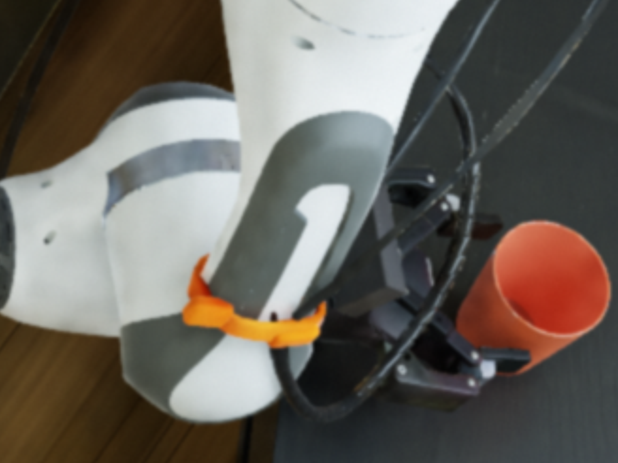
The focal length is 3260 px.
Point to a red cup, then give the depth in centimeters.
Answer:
(524, 302), 201.4 centimeters

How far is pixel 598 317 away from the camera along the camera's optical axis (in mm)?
1939

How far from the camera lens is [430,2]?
1502 millimetres

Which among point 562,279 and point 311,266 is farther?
point 562,279

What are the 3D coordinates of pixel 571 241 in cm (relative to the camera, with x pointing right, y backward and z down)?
(15.8, -196.2, 0.6)

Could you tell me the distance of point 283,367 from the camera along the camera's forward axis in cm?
168.4

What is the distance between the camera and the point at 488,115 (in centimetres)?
207.9

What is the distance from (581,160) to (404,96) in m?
0.535

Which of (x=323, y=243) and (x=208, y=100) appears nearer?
(x=323, y=243)

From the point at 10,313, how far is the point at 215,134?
159 mm

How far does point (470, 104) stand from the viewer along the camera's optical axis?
207.8 cm

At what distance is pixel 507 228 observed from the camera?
6.711 feet

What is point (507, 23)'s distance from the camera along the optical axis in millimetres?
2118

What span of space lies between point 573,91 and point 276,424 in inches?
13.27

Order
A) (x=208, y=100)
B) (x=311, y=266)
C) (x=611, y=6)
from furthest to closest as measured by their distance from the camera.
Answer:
(x=611, y=6) → (x=208, y=100) → (x=311, y=266)

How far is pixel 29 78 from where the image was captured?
2.501m

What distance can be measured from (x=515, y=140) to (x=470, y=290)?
142 millimetres

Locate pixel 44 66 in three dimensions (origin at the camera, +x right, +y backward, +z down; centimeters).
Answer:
(-20.3, -250.7, -12.7)
